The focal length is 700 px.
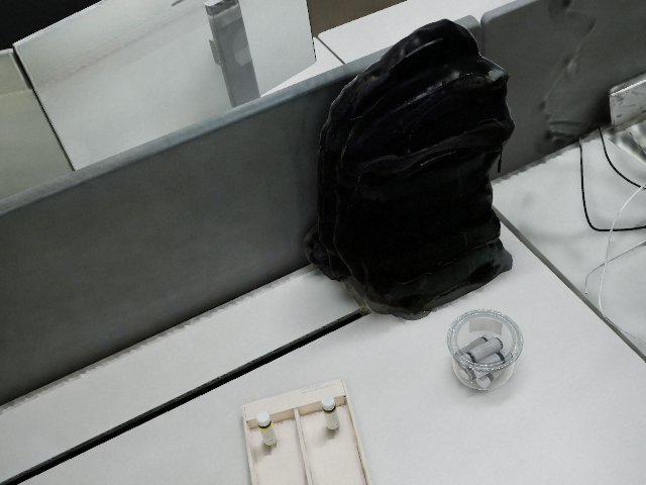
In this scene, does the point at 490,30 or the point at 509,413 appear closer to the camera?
the point at 509,413

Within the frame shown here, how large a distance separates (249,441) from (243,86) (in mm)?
752

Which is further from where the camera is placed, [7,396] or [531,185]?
[531,185]

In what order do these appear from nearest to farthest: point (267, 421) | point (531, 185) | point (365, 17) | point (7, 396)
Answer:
point (267, 421) < point (7, 396) < point (531, 185) < point (365, 17)

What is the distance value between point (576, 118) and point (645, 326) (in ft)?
1.70

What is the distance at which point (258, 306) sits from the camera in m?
1.37

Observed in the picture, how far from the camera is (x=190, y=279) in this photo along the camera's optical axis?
4.303ft

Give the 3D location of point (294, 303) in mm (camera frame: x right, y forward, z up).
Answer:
(-57, 1369, -120)

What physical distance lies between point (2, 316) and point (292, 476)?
1.809 ft

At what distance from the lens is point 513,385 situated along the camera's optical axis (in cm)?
118.6

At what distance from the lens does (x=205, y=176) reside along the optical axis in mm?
1176

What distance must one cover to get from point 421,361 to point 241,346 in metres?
0.34

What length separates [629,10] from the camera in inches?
54.81

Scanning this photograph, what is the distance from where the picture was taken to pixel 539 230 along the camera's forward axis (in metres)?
1.42

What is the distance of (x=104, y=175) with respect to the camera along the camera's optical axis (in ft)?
3.56

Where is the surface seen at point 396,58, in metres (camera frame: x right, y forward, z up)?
(0.114, 1.086, 0.287)

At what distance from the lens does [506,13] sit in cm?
125.0
